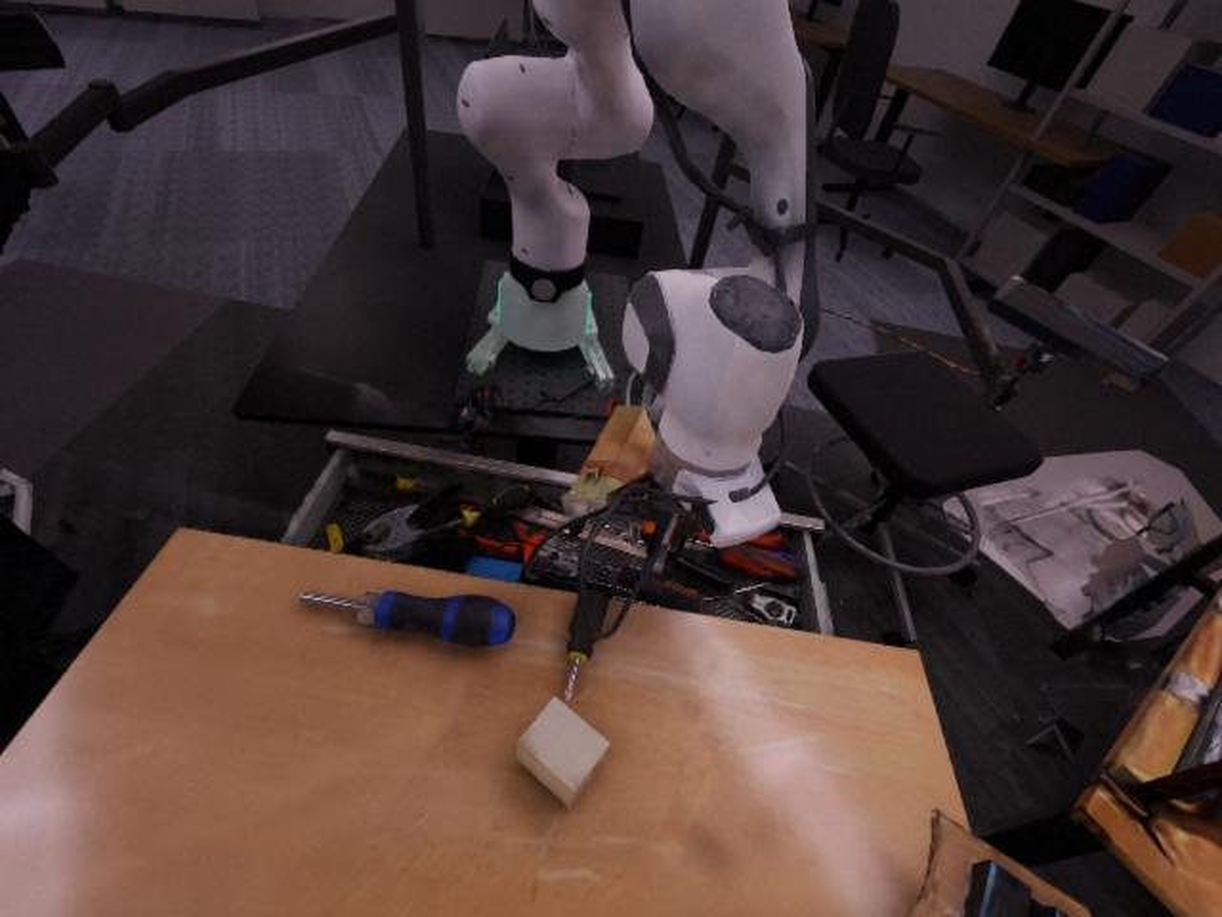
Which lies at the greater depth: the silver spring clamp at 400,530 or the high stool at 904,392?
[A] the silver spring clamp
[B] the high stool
B
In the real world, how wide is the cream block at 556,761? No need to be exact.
6 cm
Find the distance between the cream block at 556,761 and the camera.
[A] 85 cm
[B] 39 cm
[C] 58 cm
B
